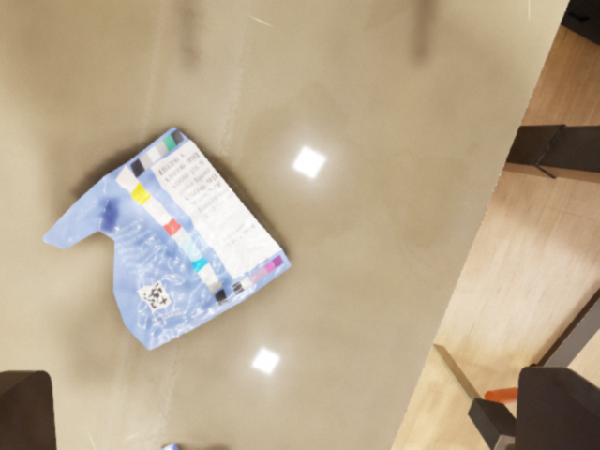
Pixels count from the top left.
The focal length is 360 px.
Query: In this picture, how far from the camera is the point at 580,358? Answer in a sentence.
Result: It's roughly 125.5 cm from the lens.
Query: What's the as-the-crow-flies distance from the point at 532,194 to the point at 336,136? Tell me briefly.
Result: Around 118.1 cm.
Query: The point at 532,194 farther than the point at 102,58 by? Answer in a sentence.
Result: My estimate is 96.5 cm.
